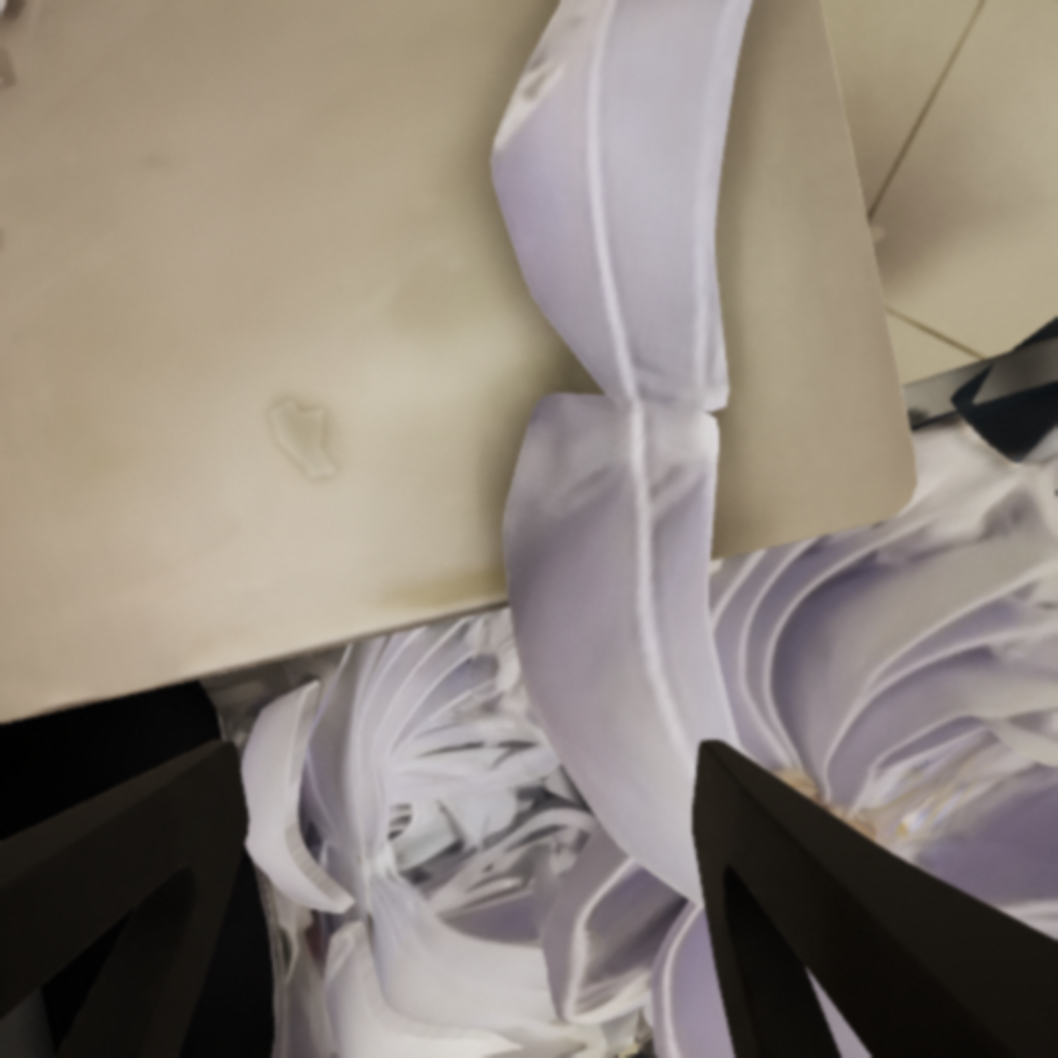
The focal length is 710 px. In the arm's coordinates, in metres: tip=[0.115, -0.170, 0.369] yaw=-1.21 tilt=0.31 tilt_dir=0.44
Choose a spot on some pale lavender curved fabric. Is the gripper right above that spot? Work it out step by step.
Pale lavender curved fabric: at (594, 513)
Going straight down, the gripper lands at: (529, 557)
Error right in the picture ≈ 0.019 m
Error up in the picture ≈ 0.032 m
Picture right, in the arm's axes = (cos(yaw), sin(yaw)) = (cos(-1.21), sin(-1.21)) = (0.353, -0.936)
Picture up, in the arm's axes = (-sin(yaw), cos(yaw)) = (0.936, 0.353)
Move = error right * picture right + error up * picture up = 0.019 * (0.353, -0.936) + 0.032 * (0.936, 0.353) = (0.037, -0.006) m
Target = tip + move = (0.115, -0.170) + (0.037, -0.006) = (0.152, -0.176) m
Length of the move = sqrt(0.037^2 + (-0.006)^2) = 0.037 m
Lined up (within 0.02 m)? 0.037 >= 0.02, so no
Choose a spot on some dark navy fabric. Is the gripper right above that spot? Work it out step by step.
Dark navy fabric: at (1019, 432)
Going straight down, the gripper lands at: (529, 557)
Error right in the picture ≈ 0.172 m
Error up in the picture ≈ 0.057 m
Picture right, in the arm's axes = (cos(yaw), sin(yaw)) = (cos(-1.21), sin(-1.21)) = (0.353, -0.936)
Picture up, in the arm's axes = (-sin(yaw), cos(yaw)) = (0.936, 0.353)
Move = error right * picture right + error up * picture up = 0.172 * (0.353, -0.936) + 0.057 * (0.936, 0.353) = (0.114, -0.141) m
Target = tip + move = (0.115, -0.170) + (0.114, -0.141) = (0.229, -0.311) m
Length of the move = sqrt(0.114^2 + (-0.141)^2) = 0.181 m
Lined up (within 0.02 m)? 0.181 >= 0.02, so no
